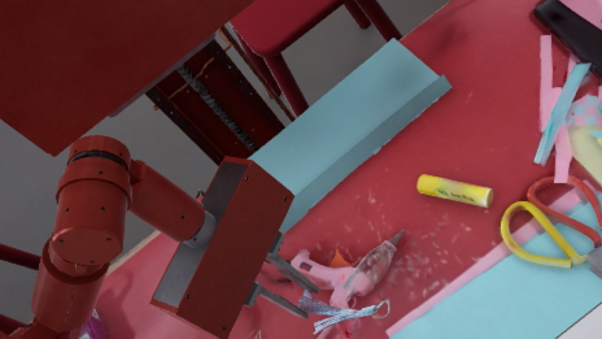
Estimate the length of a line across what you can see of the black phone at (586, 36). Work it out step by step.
Real size ≈ 4.9 cm
Edge pixels: (571, 53), (596, 26)
Size in pixels = √((596 - 571)² + (53 - 26)²) = 37 px
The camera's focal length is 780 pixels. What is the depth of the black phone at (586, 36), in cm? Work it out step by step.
Distance from the camera = focal length · real size / size in pixels = 780 · 4.9 / 37 = 103.3 cm
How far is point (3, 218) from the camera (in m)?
2.338
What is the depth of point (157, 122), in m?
2.294
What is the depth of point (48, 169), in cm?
236.8
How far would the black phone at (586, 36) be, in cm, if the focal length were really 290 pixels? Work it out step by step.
Distance from the camera = focal length · real size / size in pixels = 290 · 4.9 / 37 = 38.4 cm
